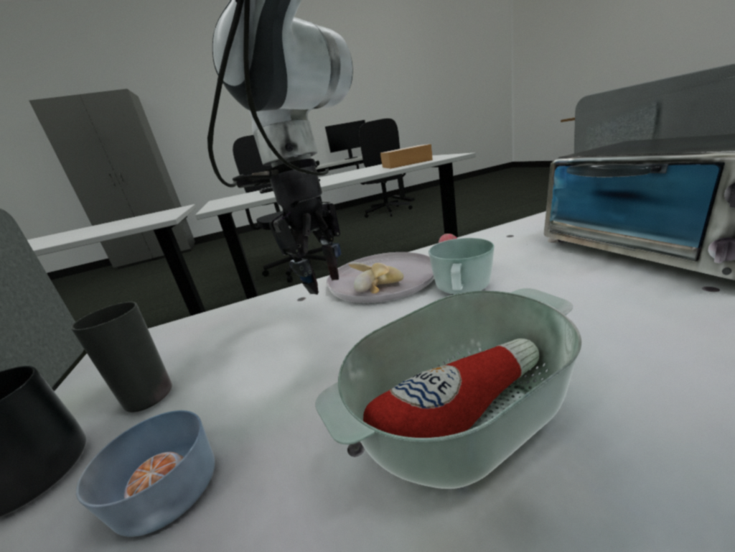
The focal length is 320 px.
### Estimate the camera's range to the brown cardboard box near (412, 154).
1.880 m, roughly.

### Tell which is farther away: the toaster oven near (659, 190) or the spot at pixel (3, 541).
I'd go with the toaster oven near (659, 190).

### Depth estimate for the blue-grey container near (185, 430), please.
The camera is 0.388 m from the blue-grey container near (185, 430).

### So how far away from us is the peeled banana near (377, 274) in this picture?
Roughly 0.708 m.

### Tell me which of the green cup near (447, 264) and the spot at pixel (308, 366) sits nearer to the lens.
The spot at pixel (308, 366) is the nearer one.

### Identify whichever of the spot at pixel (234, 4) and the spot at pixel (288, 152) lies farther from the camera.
The spot at pixel (288, 152), I'd say.

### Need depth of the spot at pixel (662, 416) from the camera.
0.330 m, roughly.

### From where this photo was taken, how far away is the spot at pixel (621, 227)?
I'd estimate 0.620 m.

